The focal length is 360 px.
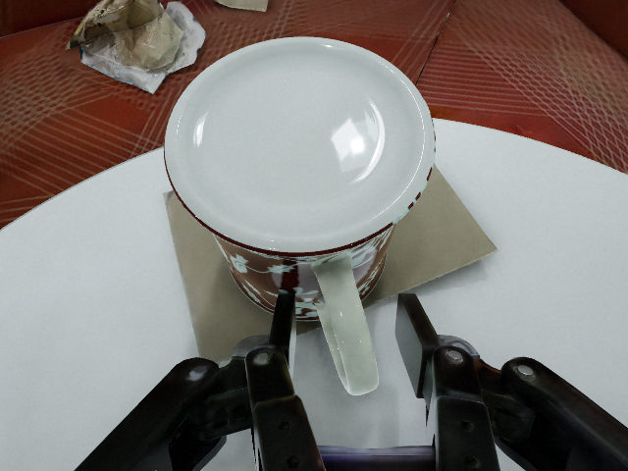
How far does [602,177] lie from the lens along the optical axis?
22.5 centimetres

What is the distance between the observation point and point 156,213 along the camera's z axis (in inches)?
8.52

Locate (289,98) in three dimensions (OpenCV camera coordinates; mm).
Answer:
(-9, -49, 130)

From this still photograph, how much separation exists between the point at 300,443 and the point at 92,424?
144 millimetres

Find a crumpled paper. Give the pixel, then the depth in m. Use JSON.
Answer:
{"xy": [125, 29], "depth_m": 0.681}

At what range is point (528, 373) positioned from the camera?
0.102 m

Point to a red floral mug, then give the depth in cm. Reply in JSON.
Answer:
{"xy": [321, 210], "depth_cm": 11.1}

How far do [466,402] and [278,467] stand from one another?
0.047 metres

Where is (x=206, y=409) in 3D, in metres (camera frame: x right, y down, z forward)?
(-0.030, 0.049, 0.102)

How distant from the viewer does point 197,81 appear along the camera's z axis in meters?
0.130

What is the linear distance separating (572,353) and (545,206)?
0.085 metres

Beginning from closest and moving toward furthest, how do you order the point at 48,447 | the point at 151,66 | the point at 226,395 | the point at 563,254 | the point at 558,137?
the point at 226,395
the point at 48,447
the point at 563,254
the point at 558,137
the point at 151,66

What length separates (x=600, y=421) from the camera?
0.285 ft

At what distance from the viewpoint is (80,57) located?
665 mm

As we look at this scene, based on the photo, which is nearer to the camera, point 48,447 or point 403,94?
point 403,94

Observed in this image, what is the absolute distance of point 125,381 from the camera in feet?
0.582

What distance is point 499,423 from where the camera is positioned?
0.106 m

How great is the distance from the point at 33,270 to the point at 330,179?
0.612 feet
